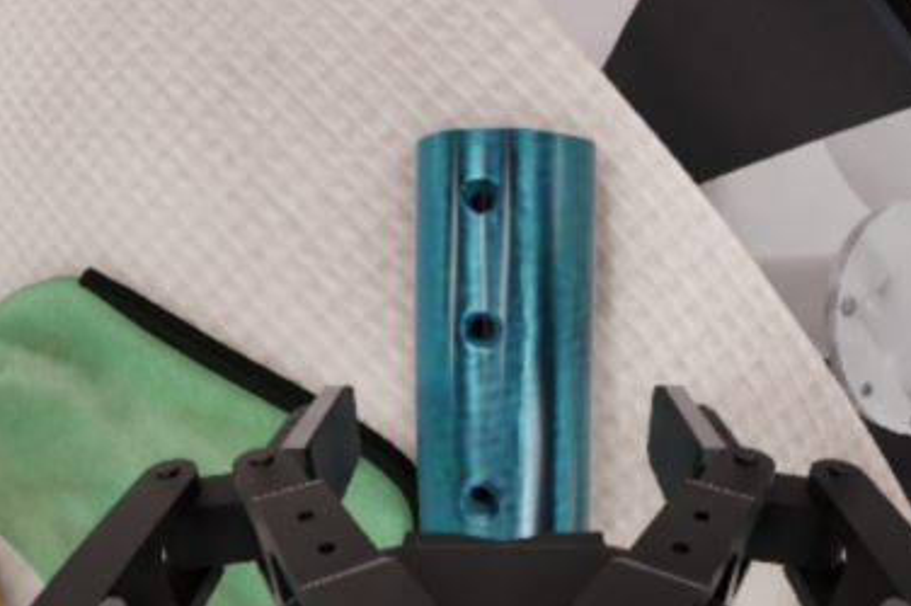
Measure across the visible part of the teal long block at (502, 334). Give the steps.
Real size ≈ 5.6 cm
Endpoints: (414, 334), (593, 334)
Size in the image = 593 - 414 = 179 px
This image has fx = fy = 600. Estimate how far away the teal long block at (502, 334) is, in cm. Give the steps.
Depth = focal length × real size / size in the image = 600 × 5.6 / 179 = 18.8 cm
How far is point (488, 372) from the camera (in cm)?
17.9
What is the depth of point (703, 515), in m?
0.083
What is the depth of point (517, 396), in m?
0.178
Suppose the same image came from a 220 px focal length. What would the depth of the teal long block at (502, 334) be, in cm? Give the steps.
Depth = focal length × real size / size in the image = 220 × 5.6 / 179 = 6.9 cm
